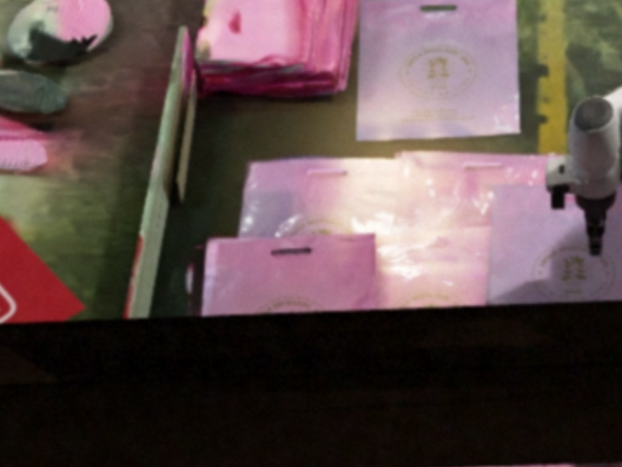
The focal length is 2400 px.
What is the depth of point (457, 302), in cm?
447.6
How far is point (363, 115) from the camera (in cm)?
479.7
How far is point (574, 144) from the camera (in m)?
4.14
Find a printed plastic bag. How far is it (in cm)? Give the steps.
Position in the image: (407, 84)
Edge pixels: (358, 69), (517, 63)
Apparent span = √((517 - 358)² + (69 - 63)²) = 159 px
Real span ≈ 32.4 cm
Depth = focal length · real span / apparent span = 2400 · 32.4 / 159 = 489.1 cm
